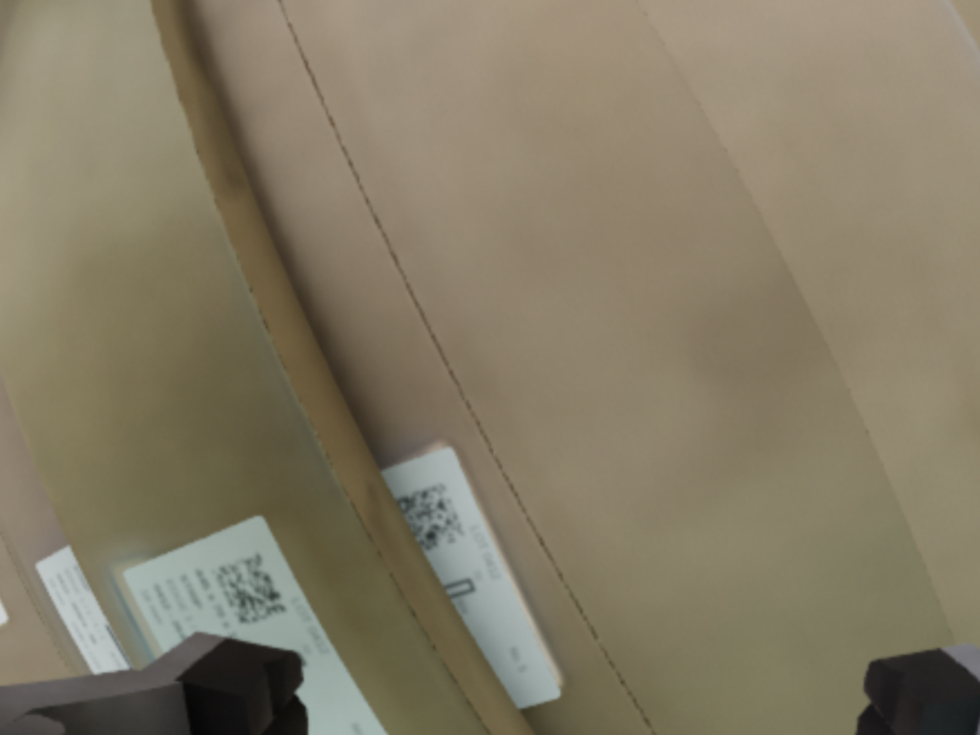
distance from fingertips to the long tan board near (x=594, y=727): 6.8 cm
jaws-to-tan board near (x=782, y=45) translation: right 4.3 cm, up 11.2 cm and forward 5.3 cm
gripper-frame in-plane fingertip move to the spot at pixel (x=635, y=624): right 1.1 cm and down 1.0 cm
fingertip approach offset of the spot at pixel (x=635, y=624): 5.6 cm
